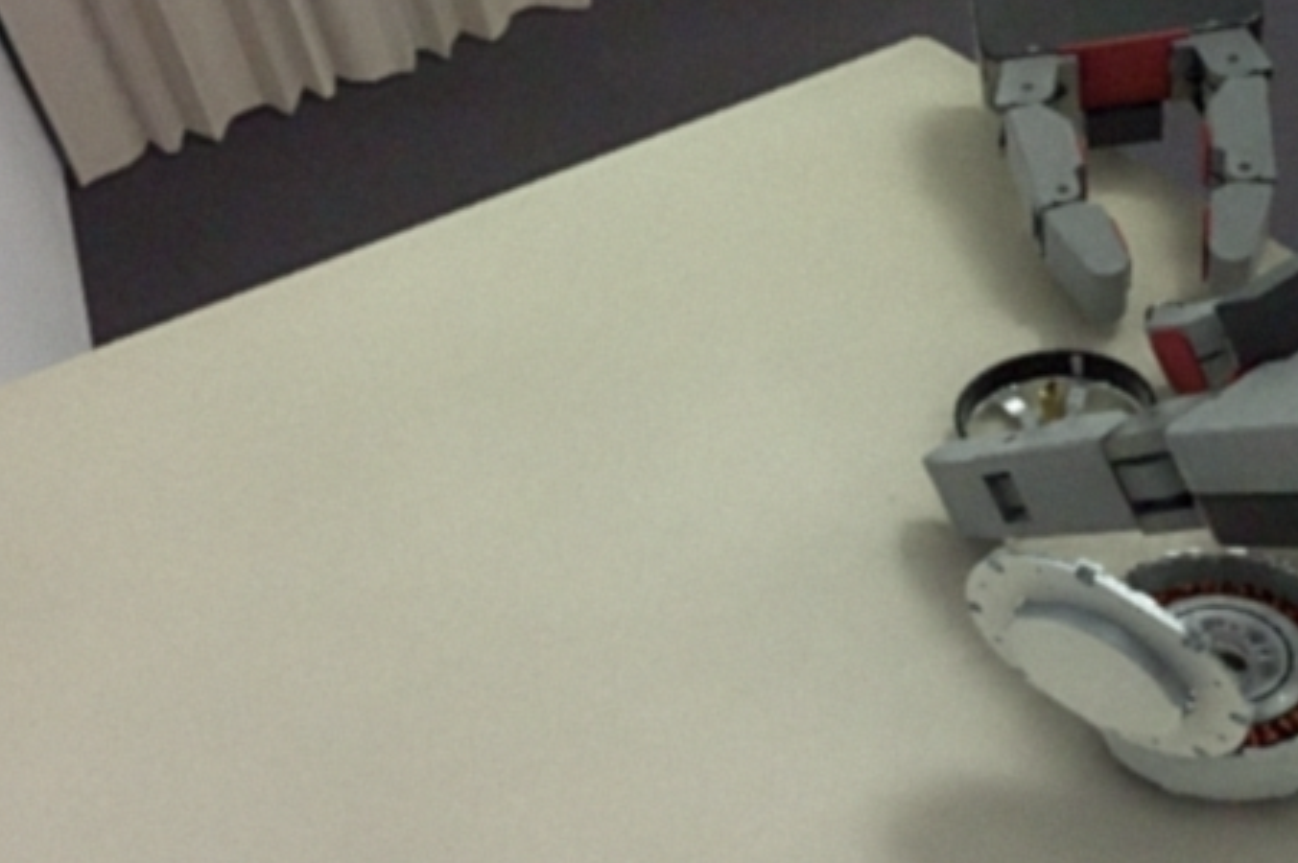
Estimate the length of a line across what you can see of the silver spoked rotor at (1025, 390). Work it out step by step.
Real size ≈ 8.0 cm
Edges: (956, 402), (1139, 372)
Apparent size = √((1139 − 956)² + (402 − 372)²) = 185 px
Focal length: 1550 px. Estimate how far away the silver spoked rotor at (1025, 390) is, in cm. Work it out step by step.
Depth = focal length × real size / apparent size = 1550 × 8.0 / 185 = 67.0 cm
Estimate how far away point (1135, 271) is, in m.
0.776
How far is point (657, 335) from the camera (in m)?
0.817
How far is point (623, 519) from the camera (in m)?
0.703
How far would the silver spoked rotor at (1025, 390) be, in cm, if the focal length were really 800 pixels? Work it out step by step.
Depth = focal length × real size / apparent size = 800 × 8.0 / 185 = 34.6 cm
